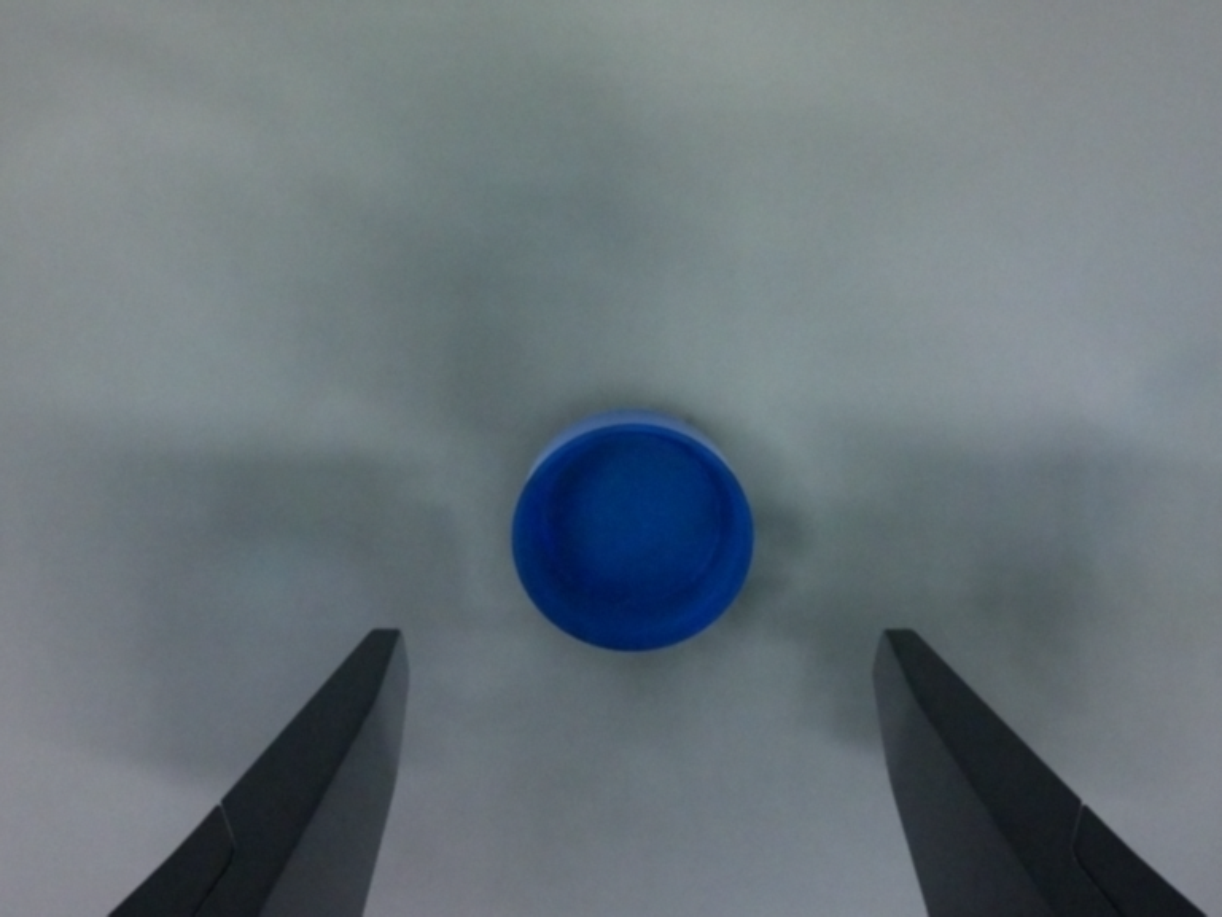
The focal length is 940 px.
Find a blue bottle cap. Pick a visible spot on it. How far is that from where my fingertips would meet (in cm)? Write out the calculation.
Where the fingertips would meet: at (641, 652), depth ≈ 13.5 cm
Blue bottle cap: at (672, 558), depth ≈ 16.7 cm
Ahead = object depth - fingertip depth = 16.7 - 13.5 = 3.2 cm
Right of the fingertips ≈ 0.6 cm
Down from the fingertips ≈ -1.0 cm
Straight-line distance = √(ahead² + right² + down²) = √(3.2² + 0.6² + (-1.0)²) = 3.4 cm
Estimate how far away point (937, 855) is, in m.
0.11
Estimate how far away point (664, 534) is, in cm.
16.6
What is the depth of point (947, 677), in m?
0.12
